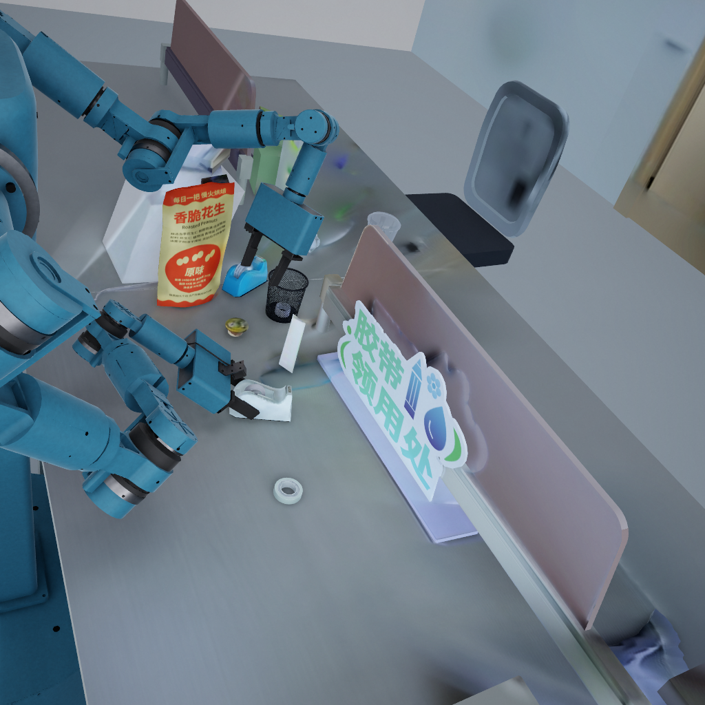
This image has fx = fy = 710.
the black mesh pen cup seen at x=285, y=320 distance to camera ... 5.3 feet
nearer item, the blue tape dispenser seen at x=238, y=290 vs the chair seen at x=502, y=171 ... the blue tape dispenser
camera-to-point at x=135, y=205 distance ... 5.5 feet
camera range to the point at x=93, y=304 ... 2.3 feet
